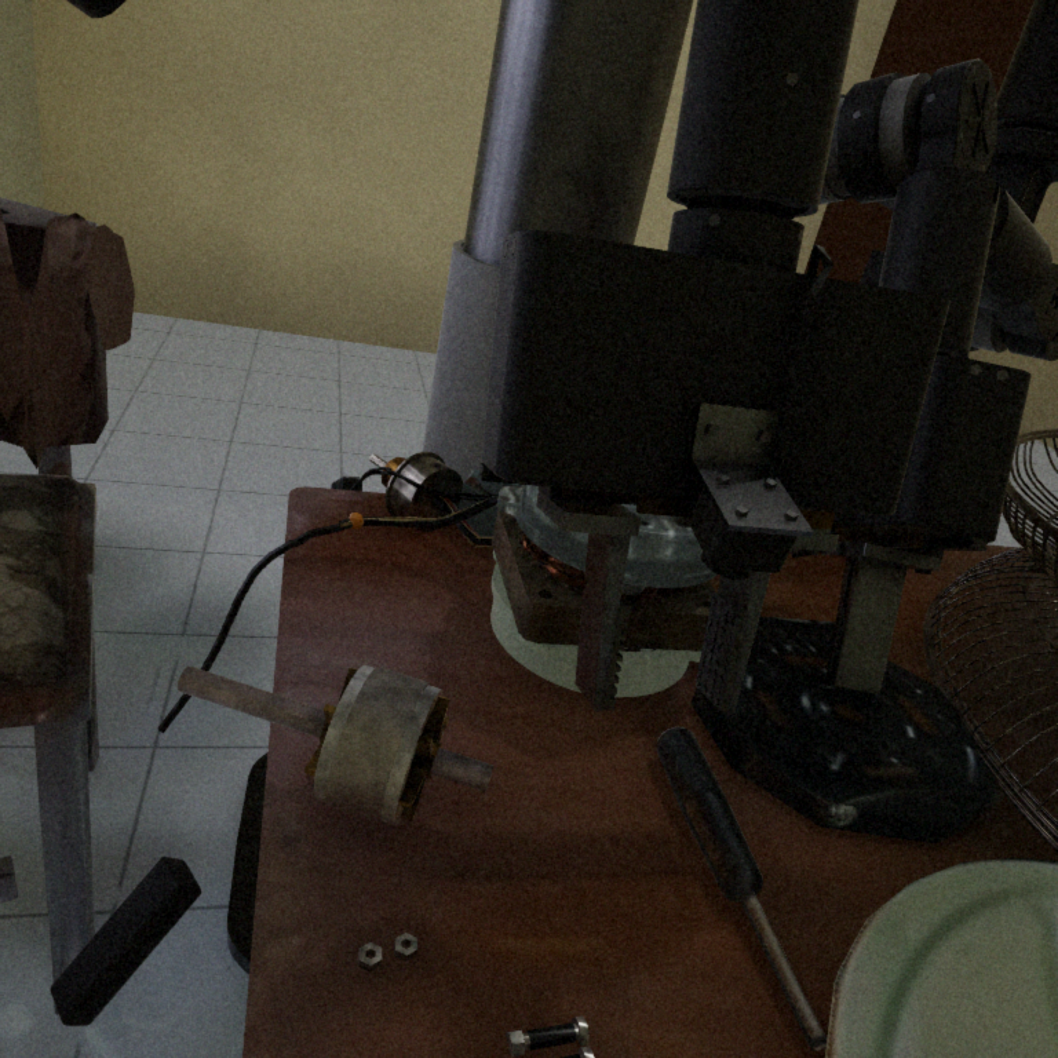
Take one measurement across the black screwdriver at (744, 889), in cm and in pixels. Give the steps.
True size ≈ 1.4 cm
Edge pixels: (727, 898), (763, 880)
Apparent size = sqrt((763 - 727)^2 + (898 - 880)^2) = 40 px
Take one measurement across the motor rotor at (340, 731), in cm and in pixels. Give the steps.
True size ≈ 12.0 cm
Edge pixels: (179, 677), (488, 781)
Apparent size = sqrt((488 - 179)^2 + (781 - 677)^2) = 326 px
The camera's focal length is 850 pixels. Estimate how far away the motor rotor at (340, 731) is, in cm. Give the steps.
Distance = focal length * true size / apparent size = 850 * 12.0 / 326 = 31.3 cm
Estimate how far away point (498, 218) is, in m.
0.74
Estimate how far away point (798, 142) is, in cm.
24.8
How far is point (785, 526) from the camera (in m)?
0.24
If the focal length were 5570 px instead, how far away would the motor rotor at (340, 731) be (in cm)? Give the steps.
Distance = focal length * true size / apparent size = 5570 * 12.0 / 326 = 205.0 cm
